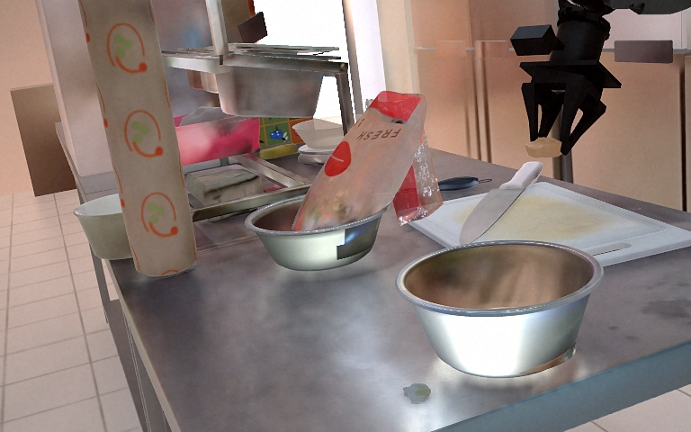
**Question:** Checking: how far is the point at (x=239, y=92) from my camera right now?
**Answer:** 113.4 cm

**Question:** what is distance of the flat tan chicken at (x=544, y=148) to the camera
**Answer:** 89.6 cm

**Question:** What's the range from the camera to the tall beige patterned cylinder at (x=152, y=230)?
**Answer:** 99.8 cm

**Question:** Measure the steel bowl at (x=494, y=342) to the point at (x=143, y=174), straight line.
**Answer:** 54.0 cm

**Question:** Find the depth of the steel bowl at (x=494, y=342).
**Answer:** 61.8 cm

